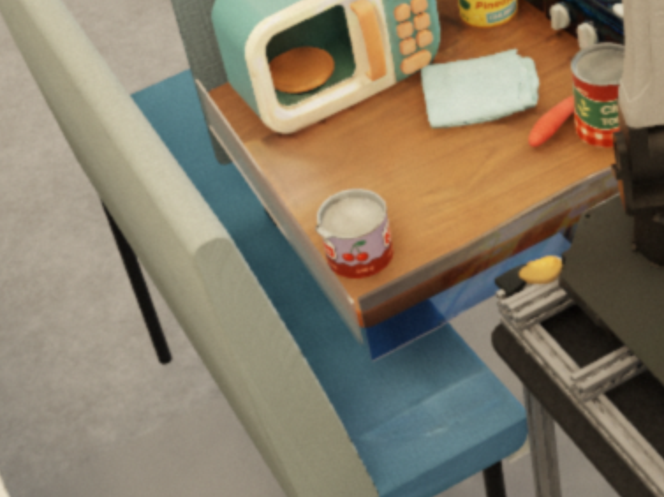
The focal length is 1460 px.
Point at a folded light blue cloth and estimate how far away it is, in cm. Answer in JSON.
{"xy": [465, 92], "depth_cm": 157.2}
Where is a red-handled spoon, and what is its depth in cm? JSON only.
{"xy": [543, 129], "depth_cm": 149.6}
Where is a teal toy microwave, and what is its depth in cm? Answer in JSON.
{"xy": [296, 67], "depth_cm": 154.7}
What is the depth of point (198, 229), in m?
1.178
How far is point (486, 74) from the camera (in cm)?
158.8
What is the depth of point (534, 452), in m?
1.456
